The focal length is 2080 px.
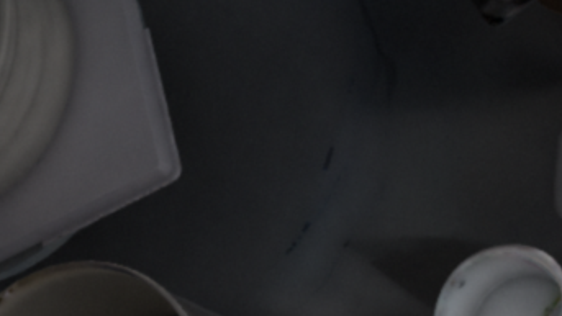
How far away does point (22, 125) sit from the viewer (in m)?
1.509

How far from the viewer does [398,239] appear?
1495 mm

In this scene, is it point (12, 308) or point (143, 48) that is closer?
point (12, 308)

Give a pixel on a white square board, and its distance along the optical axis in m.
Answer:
(71, 190), 1.510 m

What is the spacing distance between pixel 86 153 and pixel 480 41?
298mm

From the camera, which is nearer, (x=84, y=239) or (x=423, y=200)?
(x=423, y=200)

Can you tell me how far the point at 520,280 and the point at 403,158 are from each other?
317 mm

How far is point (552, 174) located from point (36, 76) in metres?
0.376

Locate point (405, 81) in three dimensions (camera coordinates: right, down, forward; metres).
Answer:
(0.092, -0.057, 1.532)

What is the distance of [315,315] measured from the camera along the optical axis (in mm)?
1513

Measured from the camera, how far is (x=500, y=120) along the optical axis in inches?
58.28

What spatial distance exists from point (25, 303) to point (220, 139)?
263 mm

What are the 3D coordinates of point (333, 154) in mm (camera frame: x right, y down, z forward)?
(39, -2, 1546)

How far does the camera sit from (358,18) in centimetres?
157.1

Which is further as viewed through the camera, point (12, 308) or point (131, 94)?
point (131, 94)

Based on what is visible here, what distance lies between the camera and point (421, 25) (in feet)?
5.049

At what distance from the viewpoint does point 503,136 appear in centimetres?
147.5

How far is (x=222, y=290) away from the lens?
1.563 m
